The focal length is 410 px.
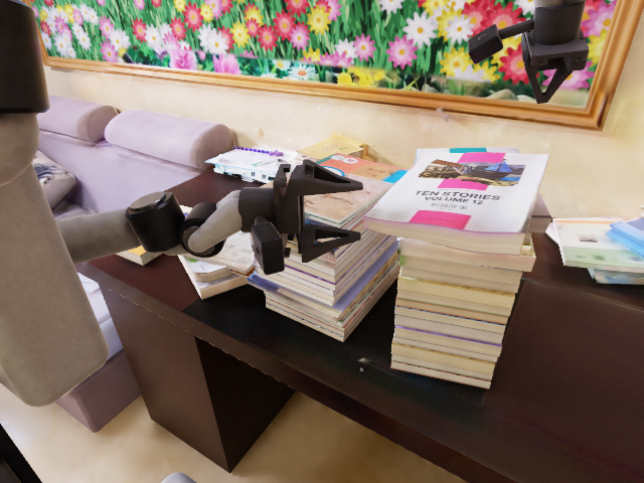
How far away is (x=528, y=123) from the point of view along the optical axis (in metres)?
1.05

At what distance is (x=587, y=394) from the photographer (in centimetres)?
64.1

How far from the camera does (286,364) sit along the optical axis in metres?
0.71

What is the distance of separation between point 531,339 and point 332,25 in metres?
1.01

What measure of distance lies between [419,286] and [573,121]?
2.346 feet

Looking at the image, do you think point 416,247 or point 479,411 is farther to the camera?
point 479,411

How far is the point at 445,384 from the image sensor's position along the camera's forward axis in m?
0.66

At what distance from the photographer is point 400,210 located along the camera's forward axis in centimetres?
49.2

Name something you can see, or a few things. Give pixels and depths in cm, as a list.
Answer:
- stacked book (461,379): 66.0 cm
- stacked textbook (328,270): 67.6 cm
- exercise book (326,148): 129.6 cm

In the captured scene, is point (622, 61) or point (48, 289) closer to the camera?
point (48, 289)

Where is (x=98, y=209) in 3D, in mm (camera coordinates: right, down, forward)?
(-1081, -153, 1989)

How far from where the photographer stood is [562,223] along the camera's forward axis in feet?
3.29

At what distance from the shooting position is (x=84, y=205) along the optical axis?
204.4cm

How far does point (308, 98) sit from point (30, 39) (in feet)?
3.96

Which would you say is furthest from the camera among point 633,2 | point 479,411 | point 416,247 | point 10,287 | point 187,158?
point 187,158

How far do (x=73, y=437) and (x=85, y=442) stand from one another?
0.05 metres

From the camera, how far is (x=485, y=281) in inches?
21.96

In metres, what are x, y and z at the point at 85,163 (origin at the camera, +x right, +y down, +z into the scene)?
(-1.163, -0.383, 2.022)
